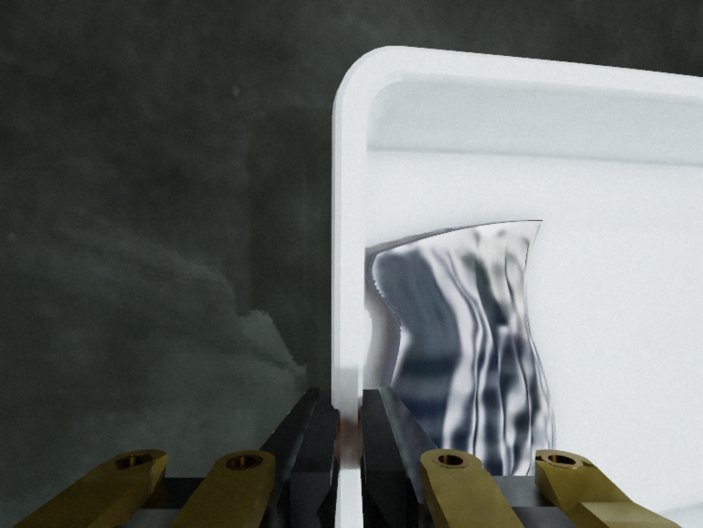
Q: Give me the depth of point 500,465. Round it. Tell me briefly.
A: I'd estimate 17 centimetres.
Q: Camera distance of point 467,354? Round it. Tell me briefly.
A: 15 centimetres.
Q: Could you figure out which of point 664,134 and point 622,389 is farther away? Tell me briefly.
A: It would be point 622,389.
Q: how far is point 674,512 from point 622,389 in real life
Round it. Tell me briefly.
A: About 9 centimetres apart.
Q: Say the depth of point 674,512. Round it. Tell me briefly.
A: 22 centimetres, roughly.
Q: which one is more distant point 457,213 or point 430,94
Tell me briefly.
A: point 457,213
